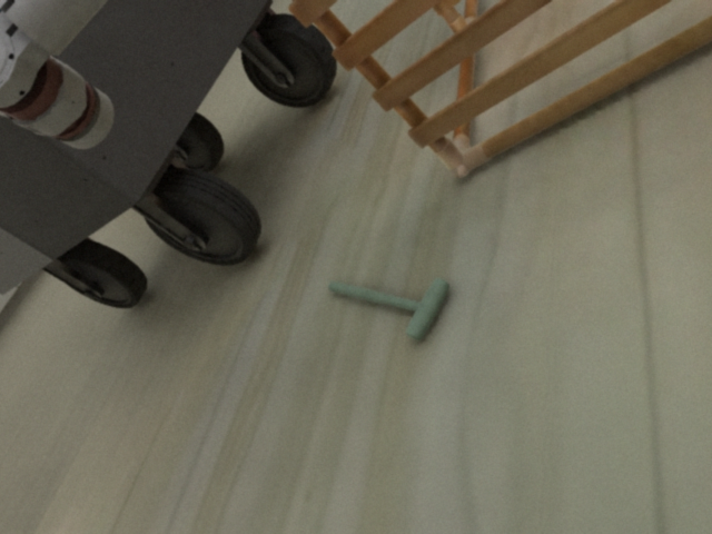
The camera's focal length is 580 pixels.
distance from the green mallet at 423,319 to the wooden slatted shelf rack at 599,26 is roughly 0.27 meters
In camera coordinates, the green mallet at 423,319 has a depth of 0.49 meters.
Measured point to point, pixel 122,268 and pixel 161,375 are 0.28 meters apart.
Relative to the camera, the wooden slatted shelf rack at 599,26 sits at a depth of 0.45 meters.
The distance between the lens and pixel 151,198 is 0.76 meters.
The scene depth at pixel 267,146 is 1.14 meters.
In the comparison between pixel 161,375 and pixel 82,10, the closer to the camera is pixel 82,10.
The distance between the lens and pixel 139,71 is 0.71 meters.
